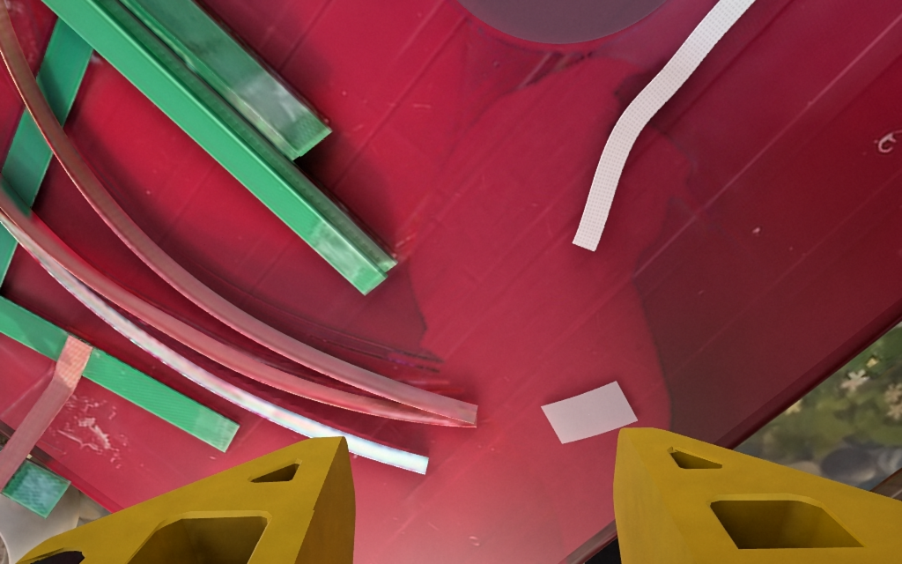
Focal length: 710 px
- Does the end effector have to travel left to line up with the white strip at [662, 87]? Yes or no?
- No
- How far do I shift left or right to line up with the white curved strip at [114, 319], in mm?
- 140 mm left
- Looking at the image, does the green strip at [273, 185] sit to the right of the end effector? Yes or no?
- No
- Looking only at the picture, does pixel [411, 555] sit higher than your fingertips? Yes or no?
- No
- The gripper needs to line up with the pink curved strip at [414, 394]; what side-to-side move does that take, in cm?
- 1.9 cm left
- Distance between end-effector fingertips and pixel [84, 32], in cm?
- Roughly 23.1 cm
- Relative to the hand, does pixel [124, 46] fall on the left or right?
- Left
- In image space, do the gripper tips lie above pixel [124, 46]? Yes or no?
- No
